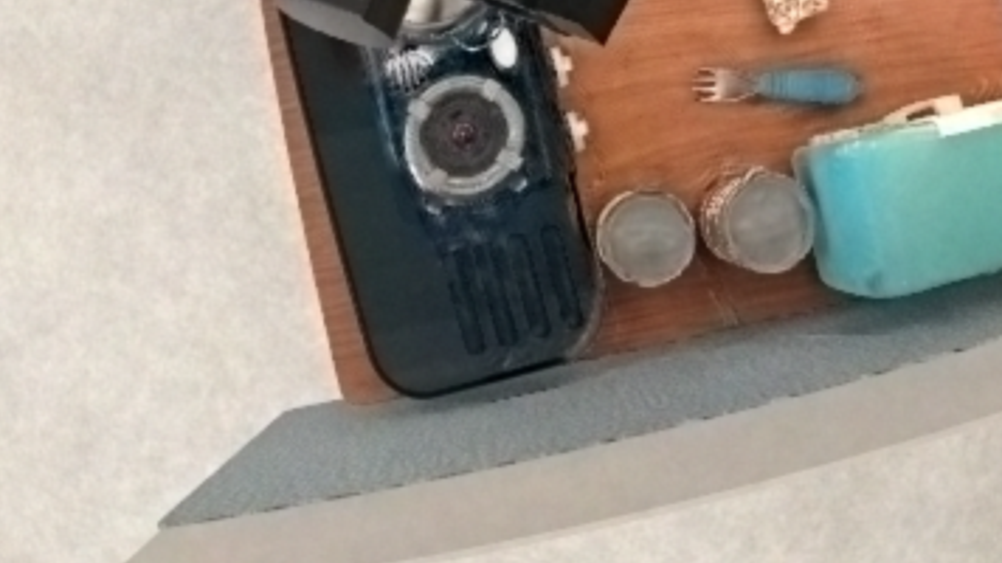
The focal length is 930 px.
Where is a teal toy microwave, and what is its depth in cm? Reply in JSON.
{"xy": [955, 223], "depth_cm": 53.0}
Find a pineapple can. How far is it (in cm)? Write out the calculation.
Pixel: (640, 249)
Edges: (596, 237), (695, 237)
Span in the image = 695 − 596 = 99 px
Physical span ≈ 6.9 cm
Depth = focal length × physical span / span in the image = 930 × 6.9 / 99 = 64.8 cm
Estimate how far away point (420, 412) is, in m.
0.68
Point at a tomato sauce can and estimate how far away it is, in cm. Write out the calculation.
Pixel: (752, 237)
Edges: (742, 264), (776, 174)
Span in the image = √((776 − 742)² + (264 − 174)²) = 96 px
Physical span ≈ 6.5 cm
Depth = focal length × physical span / span in the image = 930 × 6.5 / 96 = 63.0 cm
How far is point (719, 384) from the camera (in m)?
0.56
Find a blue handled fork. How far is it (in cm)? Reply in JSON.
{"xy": [837, 91], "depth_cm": 66.2}
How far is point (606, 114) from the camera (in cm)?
68.0
